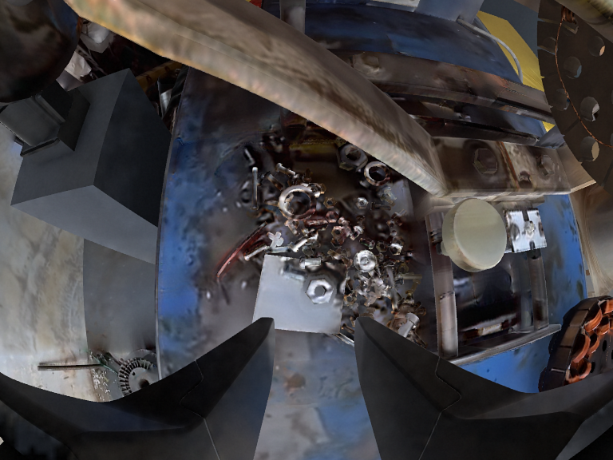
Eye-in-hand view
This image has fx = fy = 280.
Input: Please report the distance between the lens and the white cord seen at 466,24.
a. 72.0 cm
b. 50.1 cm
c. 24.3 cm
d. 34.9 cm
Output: c
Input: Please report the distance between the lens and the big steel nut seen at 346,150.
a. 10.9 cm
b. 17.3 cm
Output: b
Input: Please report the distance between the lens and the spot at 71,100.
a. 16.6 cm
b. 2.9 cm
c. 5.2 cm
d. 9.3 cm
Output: a
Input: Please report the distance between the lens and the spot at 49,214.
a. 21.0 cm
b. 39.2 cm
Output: a
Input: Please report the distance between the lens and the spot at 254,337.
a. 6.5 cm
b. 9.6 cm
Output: a
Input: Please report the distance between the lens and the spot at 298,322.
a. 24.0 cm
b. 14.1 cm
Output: b
